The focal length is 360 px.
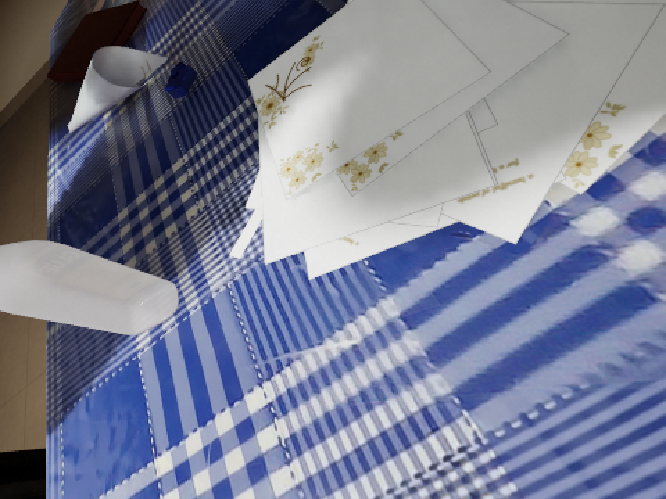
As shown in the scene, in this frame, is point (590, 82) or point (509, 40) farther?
point (509, 40)

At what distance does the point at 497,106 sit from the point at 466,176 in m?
0.040

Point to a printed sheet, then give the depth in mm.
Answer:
[396, 57], 205 mm

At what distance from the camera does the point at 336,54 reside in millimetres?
228

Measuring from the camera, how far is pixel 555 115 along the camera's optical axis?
159mm

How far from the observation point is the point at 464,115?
17.5cm

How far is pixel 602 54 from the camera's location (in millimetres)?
159

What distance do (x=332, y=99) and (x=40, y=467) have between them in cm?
47.8

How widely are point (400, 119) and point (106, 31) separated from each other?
0.439 meters

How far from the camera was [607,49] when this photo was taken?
15.9 centimetres

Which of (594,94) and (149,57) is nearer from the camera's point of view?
(594,94)

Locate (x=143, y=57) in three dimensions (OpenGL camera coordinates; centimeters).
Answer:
(-19.3, 19.6, -35.9)

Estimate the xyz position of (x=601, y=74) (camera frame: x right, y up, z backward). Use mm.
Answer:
(112, 74, -157)

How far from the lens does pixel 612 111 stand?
150mm

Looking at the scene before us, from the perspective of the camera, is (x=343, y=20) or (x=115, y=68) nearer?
(x=343, y=20)

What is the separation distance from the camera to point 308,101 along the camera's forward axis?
22.4cm

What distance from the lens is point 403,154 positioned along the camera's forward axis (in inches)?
7.12

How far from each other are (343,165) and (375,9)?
0.112 m
